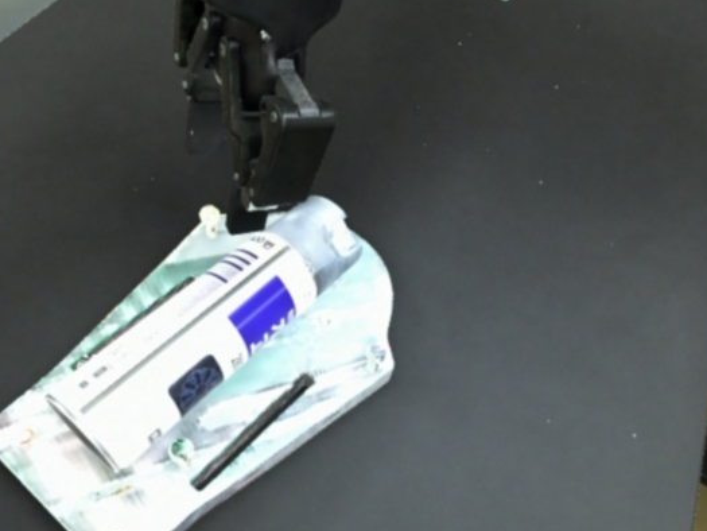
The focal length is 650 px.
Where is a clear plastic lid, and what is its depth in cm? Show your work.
Position in the image: (334, 244)
Edges: (291, 208), (344, 273)
Size in pixels = √((344 − 291)² + (273 − 208)²) = 84 px
Real size ≈ 5.7 cm
Depth = focal length × real size / size in pixels = 650 × 5.7 / 84 = 44.1 cm
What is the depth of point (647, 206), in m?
0.607
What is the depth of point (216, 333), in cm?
38.0
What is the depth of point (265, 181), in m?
0.294
